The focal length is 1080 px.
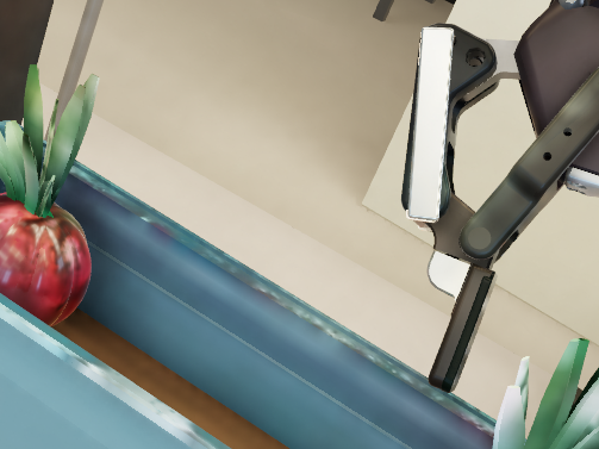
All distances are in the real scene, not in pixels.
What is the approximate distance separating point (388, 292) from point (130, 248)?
1730 millimetres

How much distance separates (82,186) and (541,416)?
189 millimetres

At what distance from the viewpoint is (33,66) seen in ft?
1.142

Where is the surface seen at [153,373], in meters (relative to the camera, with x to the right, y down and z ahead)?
(-0.051, 0.052, 0.377)

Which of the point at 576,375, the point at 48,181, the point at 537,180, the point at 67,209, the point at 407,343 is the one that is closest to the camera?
the point at 576,375

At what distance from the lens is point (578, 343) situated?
10.27 inches

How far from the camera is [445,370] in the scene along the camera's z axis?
315mm

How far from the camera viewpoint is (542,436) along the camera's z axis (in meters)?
0.277

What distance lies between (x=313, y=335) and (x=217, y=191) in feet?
6.036

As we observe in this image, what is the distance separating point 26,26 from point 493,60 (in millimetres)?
176

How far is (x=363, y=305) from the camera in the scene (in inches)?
79.08

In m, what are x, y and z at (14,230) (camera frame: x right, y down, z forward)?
(-0.089, 0.002, 0.338)

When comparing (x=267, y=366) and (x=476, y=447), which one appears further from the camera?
(x=267, y=366)

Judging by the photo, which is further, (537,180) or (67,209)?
(67,209)

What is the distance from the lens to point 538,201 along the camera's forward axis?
1.031ft

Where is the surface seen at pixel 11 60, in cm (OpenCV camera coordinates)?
(-10.6, -6.1, 39.9)

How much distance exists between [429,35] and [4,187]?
0.561 ft

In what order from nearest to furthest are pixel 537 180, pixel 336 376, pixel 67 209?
pixel 537 180
pixel 336 376
pixel 67 209

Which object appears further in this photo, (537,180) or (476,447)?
(476,447)

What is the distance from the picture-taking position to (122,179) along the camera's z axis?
207.5 cm

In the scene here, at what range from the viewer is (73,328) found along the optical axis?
382 mm

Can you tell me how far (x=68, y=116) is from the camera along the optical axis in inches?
13.28

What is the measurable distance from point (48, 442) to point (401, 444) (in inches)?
4.58
